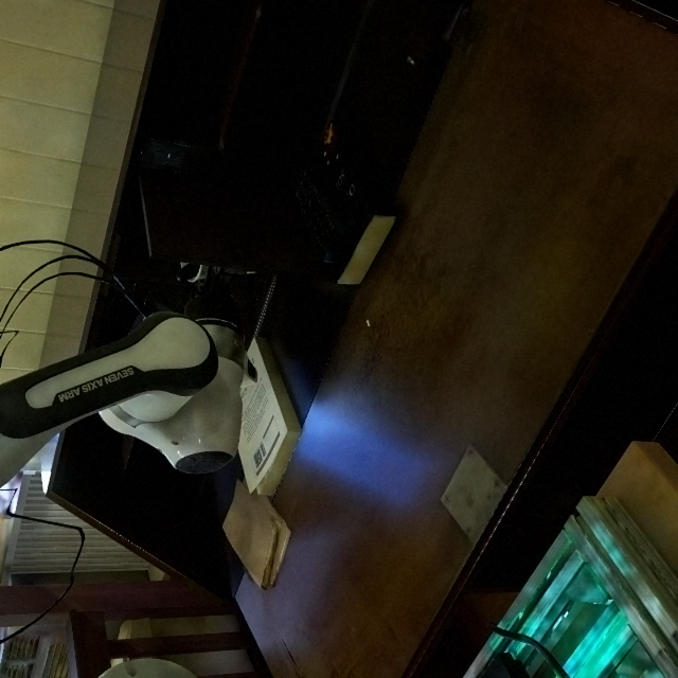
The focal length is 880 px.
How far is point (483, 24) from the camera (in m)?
0.90
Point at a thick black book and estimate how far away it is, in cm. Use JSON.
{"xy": [362, 194], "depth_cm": 102.3}
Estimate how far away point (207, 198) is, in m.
1.18
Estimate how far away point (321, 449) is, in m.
1.14
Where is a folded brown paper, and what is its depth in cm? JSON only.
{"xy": [262, 521], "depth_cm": 125.7}
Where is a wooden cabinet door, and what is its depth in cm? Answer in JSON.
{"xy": [256, 227], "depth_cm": 118.6}
